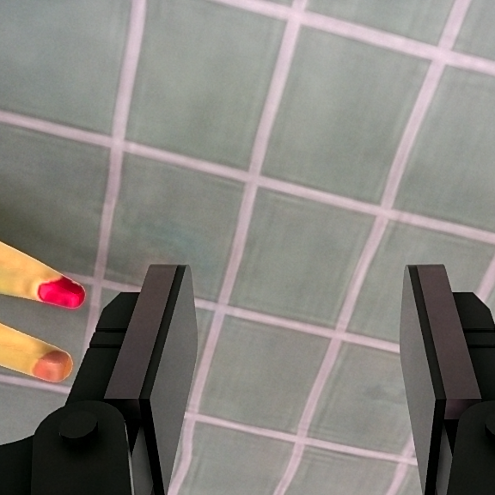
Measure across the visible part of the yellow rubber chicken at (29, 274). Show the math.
Physical size ≈ 1.1 cm
Opposite edges: (18, 297), (37, 260)
Apparent size = √((37 - 18)² + (297 - 260)²) = 42 px
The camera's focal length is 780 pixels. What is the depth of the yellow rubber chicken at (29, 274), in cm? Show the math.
Distance from the camera = focal length × physical size / apparent size = 780 × 1.1 / 42 = 20.4 cm
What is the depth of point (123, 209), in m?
0.225
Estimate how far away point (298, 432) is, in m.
0.269
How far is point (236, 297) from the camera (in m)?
0.240
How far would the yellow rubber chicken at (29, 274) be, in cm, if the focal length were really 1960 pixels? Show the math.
Distance from the camera = focal length × physical size / apparent size = 1960 × 1.1 / 42 = 51.3 cm
